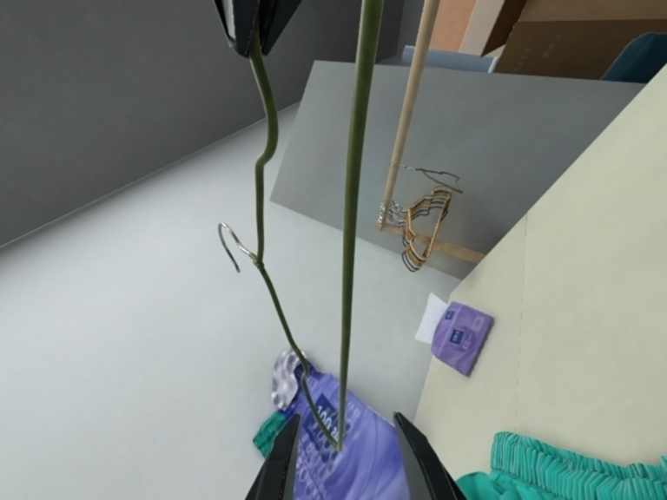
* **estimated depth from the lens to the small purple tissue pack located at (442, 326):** 41.0 centimetres
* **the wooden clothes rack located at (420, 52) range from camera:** 36.8 centimetres
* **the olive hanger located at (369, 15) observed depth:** 3.9 centimetres
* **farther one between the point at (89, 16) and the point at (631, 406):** The point at (89, 16)
